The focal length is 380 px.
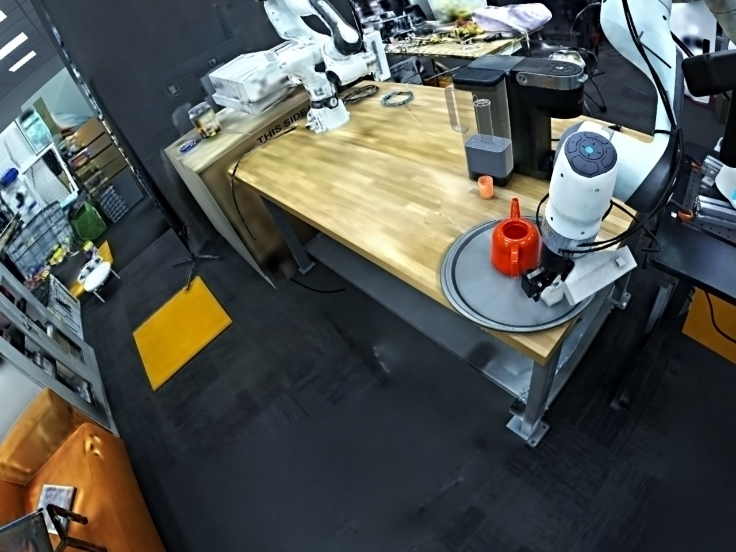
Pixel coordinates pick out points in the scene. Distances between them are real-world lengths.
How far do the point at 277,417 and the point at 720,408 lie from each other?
1.818 m

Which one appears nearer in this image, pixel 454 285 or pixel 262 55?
pixel 454 285

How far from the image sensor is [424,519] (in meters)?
1.100

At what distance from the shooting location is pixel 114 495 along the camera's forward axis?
3.366 ft

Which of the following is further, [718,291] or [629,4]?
[718,291]

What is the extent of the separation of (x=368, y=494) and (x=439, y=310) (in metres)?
0.768

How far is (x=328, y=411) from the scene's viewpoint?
4.885 feet

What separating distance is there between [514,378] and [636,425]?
1.695 feet

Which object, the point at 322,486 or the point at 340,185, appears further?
the point at 322,486

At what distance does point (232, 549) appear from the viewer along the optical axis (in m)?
1.159

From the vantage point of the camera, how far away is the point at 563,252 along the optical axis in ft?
1.666

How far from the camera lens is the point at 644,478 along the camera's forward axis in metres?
0.928

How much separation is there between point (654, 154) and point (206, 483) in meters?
1.813

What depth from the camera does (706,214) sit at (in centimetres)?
64.9

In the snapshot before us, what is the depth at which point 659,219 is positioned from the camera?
751 millimetres

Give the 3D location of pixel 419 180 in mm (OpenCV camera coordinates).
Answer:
(151, -279, 1090)

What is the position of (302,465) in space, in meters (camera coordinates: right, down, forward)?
(-0.257, 0.741, 1.354)

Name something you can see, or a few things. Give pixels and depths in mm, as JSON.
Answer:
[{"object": "water tank lid", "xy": [474, 73], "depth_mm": 800}, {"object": "white box", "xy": [236, 75], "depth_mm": 1773}, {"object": "orange teapot", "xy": [517, 242], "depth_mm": 710}, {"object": "chair", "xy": [21, 532], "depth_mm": 626}, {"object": "transparent container", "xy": [489, 127], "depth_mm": 847}]
